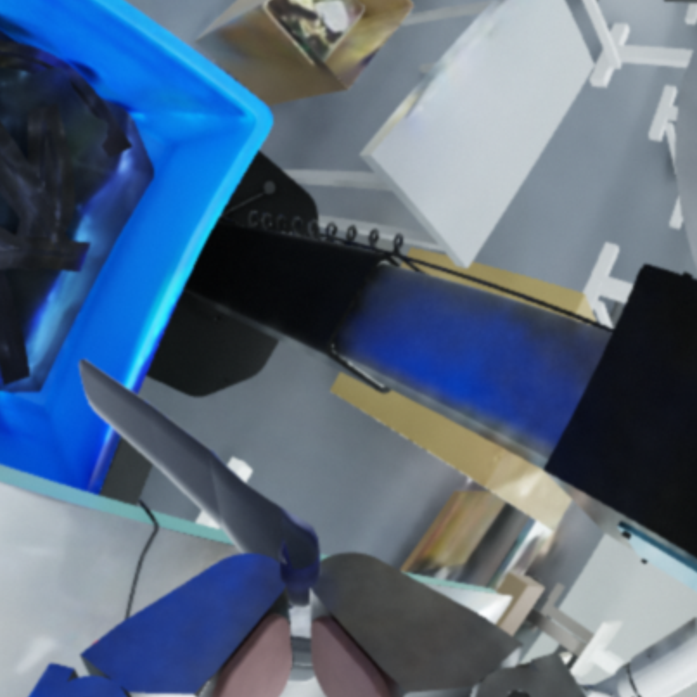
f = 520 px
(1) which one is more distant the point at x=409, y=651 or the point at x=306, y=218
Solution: The point at x=306, y=218.
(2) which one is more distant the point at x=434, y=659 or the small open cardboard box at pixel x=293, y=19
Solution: The small open cardboard box at pixel x=293, y=19.
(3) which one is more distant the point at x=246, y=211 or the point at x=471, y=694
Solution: The point at x=246, y=211.
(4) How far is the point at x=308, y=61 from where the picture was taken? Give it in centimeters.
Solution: Around 99.2 centimeters.
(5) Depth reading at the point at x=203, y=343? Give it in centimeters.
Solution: Around 106.7 centimeters.
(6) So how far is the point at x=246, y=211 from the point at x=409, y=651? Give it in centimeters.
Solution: Around 103.7 centimeters.
